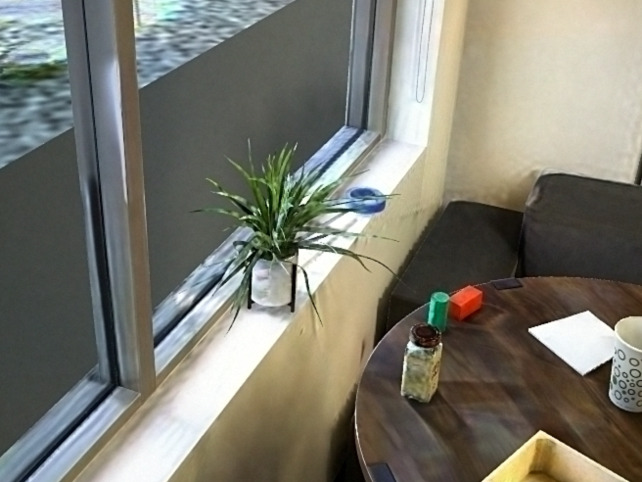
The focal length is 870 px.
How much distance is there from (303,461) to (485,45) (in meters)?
1.341

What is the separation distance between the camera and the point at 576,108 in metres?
2.582

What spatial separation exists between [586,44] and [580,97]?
0.159 metres

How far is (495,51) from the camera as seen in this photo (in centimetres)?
259.9

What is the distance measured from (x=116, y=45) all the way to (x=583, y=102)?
1.749 m

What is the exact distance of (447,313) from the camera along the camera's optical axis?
4.651 ft

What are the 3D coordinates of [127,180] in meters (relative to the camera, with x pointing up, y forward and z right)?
(0.089, 1.287, -0.285)

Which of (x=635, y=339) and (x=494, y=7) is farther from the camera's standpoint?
(x=494, y=7)

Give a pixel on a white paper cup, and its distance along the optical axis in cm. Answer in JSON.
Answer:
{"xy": [638, 390], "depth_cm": 120.4}

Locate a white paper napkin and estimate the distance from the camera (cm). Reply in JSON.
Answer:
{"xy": [592, 342], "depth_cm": 136.3}

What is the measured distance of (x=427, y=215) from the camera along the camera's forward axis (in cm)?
272.8

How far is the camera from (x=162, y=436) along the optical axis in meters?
1.448

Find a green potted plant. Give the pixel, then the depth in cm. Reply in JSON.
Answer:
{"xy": [275, 265], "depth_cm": 168.7}

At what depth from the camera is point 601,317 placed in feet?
4.691

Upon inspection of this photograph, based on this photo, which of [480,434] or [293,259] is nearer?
[480,434]

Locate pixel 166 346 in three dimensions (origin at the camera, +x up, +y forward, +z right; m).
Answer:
(-0.193, 1.603, -0.283)

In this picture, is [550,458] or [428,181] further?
[428,181]

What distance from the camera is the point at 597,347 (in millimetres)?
1352

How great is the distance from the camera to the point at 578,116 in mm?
2590

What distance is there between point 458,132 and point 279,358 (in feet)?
4.259
